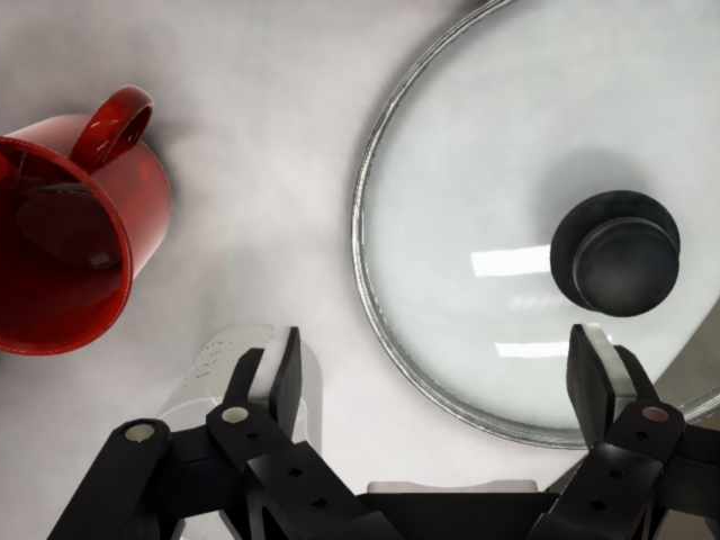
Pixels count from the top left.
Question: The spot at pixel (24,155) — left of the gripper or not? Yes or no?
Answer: Yes.

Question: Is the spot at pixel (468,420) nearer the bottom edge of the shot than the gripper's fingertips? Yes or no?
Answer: Yes.

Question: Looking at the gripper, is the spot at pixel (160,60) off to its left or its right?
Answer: left

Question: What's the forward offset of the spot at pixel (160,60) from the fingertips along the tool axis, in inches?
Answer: 6.6

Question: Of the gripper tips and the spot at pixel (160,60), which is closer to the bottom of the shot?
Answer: The gripper tips.

